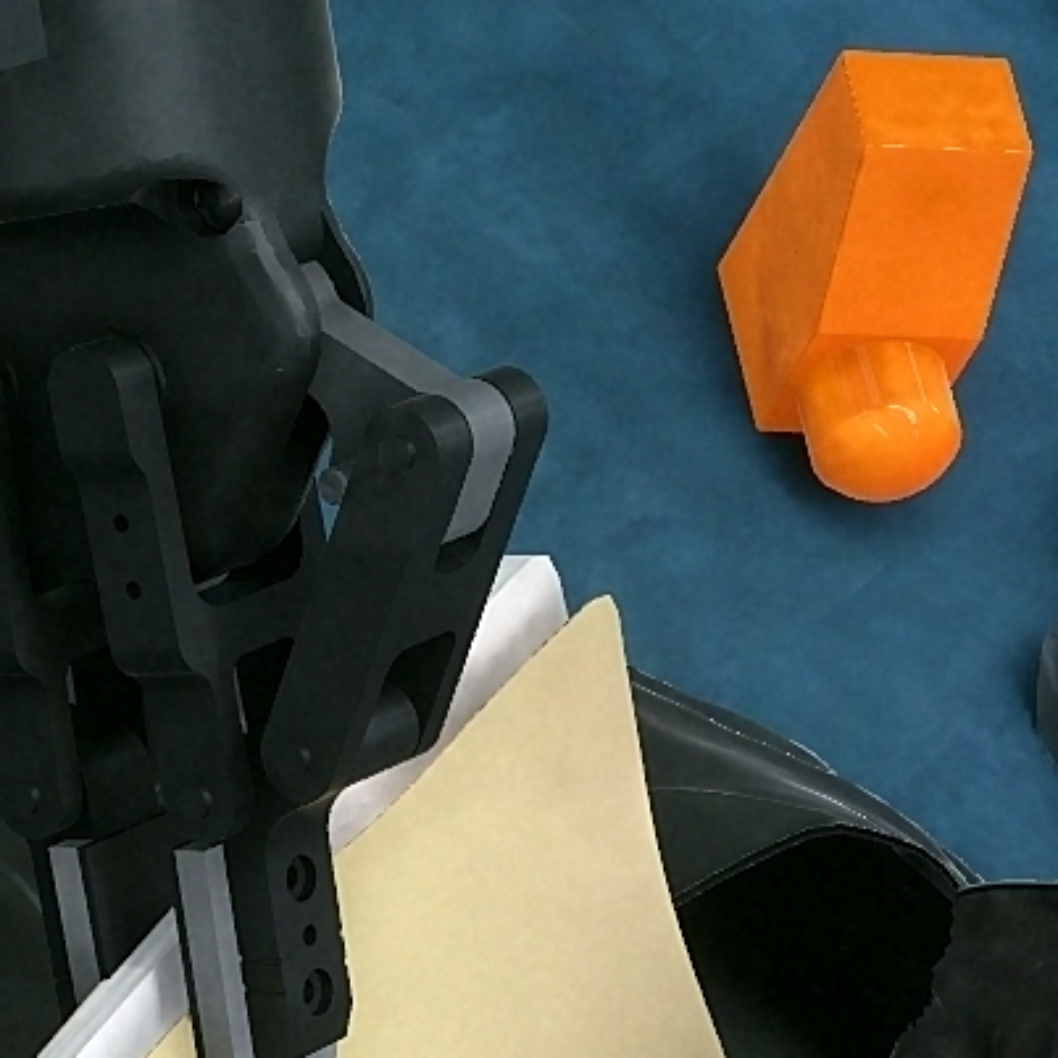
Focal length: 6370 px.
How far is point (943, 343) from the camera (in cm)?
111.4
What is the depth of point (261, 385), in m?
0.823
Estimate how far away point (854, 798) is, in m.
1.023
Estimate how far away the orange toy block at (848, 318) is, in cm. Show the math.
Physical size ~ 7.3 cm
Endpoints: (812, 465), (913, 55)
Size in pixels = sqrt((913 - 812)**2 + (465 - 55)**2) = 422 px
Depth = focal length * physical size / size in pixels = 6370 * 7.3 / 422 = 110.2 cm
